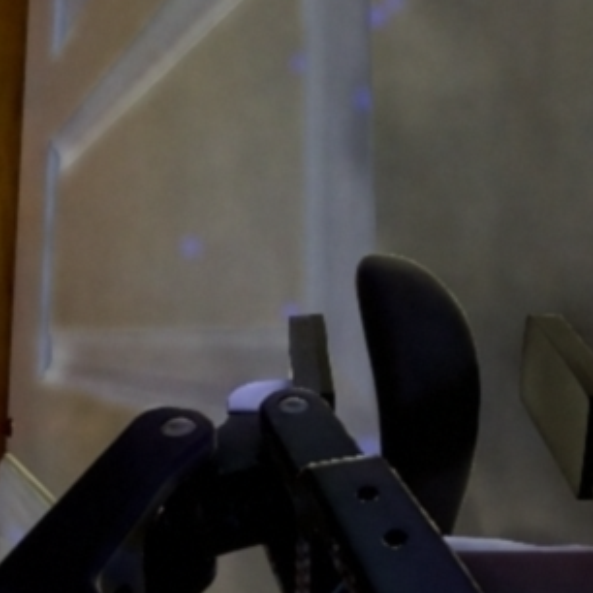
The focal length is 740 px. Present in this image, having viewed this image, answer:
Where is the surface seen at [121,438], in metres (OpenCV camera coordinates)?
(-0.027, 0.021, 0.113)

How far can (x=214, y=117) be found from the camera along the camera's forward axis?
37.4 centimetres

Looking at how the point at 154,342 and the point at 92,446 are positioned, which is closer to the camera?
the point at 154,342

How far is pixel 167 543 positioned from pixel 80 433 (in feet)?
1.676

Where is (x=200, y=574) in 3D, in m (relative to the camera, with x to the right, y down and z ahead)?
(-0.015, 0.043, 0.120)

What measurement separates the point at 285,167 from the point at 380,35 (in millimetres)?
76

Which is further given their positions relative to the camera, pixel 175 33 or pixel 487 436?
pixel 175 33

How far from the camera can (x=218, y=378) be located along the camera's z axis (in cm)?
38.4

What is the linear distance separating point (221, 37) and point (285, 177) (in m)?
0.111

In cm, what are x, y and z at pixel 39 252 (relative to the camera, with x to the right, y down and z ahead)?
(-28.5, -4.9, 81.0)

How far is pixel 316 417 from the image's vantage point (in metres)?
0.119

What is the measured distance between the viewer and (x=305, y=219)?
0.947ft

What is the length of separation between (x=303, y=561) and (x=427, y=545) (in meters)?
0.023

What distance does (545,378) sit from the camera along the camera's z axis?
0.154m

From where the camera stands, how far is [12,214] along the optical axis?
0.984 m

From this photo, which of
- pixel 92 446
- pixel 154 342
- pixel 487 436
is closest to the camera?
pixel 487 436

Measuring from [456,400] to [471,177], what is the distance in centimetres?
8.3

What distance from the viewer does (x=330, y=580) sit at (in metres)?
0.102

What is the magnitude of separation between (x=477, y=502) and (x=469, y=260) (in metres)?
0.065

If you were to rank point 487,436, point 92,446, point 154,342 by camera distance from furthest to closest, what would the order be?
1. point 92,446
2. point 154,342
3. point 487,436

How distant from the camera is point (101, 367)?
592mm

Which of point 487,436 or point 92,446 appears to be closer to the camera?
point 487,436

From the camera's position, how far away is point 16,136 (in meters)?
0.990
